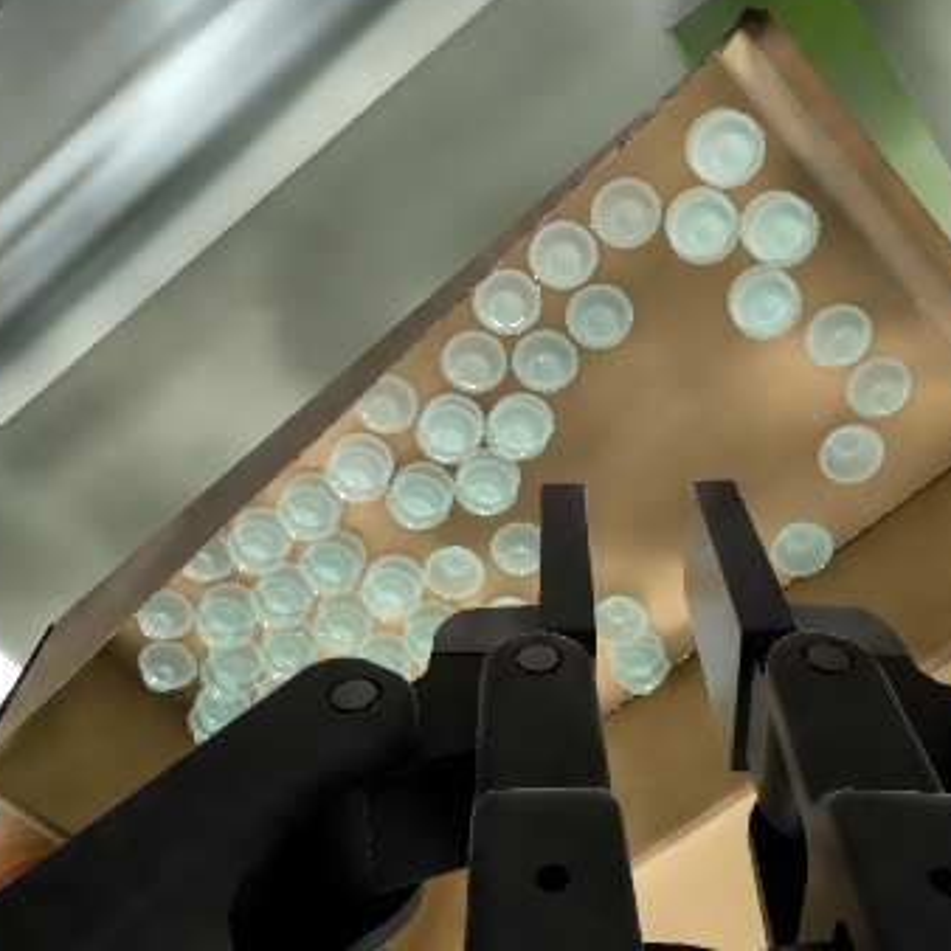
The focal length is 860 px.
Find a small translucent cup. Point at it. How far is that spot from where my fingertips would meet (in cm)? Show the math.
Where the fingertips would meet: pixel (635, 544), depth ~ 13.6 cm
Small translucent cup: pixel (867, 389), depth ~ 17.6 cm
Ahead = object depth - fingertip depth = 17.6 - 13.6 = 4.0 cm
Right of the fingertips ~ 5.2 cm
Down from the fingertips ~ -2.4 cm
Straight-line distance = sqrt(ahead**2 + right**2 + down**2) = sqrt(4.0**2 + 5.2**2 + (-2.4)**2) = 7.0 cm
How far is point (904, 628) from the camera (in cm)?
16.6
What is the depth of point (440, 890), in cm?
21.1
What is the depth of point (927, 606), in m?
0.17
